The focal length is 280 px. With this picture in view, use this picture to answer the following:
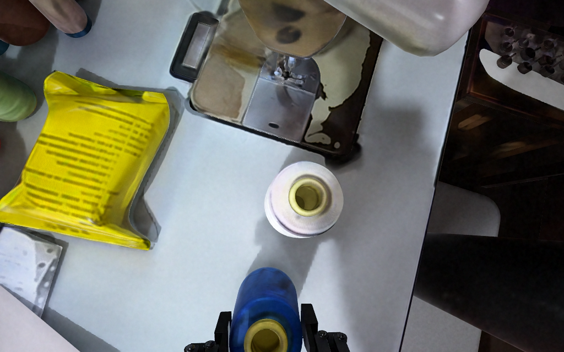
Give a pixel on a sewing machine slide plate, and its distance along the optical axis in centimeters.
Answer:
(264, 114), 29.7 centimeters

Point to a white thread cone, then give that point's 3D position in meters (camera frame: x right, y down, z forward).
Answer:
(282,206), at (0.001, 0.019, 0.178)

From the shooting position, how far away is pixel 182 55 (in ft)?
0.989

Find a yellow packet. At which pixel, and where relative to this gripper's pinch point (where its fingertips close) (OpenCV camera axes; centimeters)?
(101, 137), offset (-14.2, -12.7, 5.3)

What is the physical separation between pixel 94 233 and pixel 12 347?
0.367 feet

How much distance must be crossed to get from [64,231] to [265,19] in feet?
0.818

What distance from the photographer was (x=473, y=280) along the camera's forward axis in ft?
1.141

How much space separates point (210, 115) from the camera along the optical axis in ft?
0.966

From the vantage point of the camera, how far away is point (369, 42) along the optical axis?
317 mm

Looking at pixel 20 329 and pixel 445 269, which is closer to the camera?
pixel 20 329

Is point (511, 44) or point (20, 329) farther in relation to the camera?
point (511, 44)

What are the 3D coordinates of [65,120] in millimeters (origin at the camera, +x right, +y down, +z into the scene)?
(-180, -46, 235)

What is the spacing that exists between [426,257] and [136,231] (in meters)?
0.428

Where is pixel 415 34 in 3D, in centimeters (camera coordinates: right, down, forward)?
(3.9, -4.1, 8.3)

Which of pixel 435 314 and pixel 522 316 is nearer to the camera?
pixel 522 316

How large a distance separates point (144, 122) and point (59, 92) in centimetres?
9.3

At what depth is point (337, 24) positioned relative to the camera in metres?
0.174

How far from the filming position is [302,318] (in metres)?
0.181

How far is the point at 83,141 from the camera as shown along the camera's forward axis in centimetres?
23.5

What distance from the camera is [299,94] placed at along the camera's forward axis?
30.2 cm
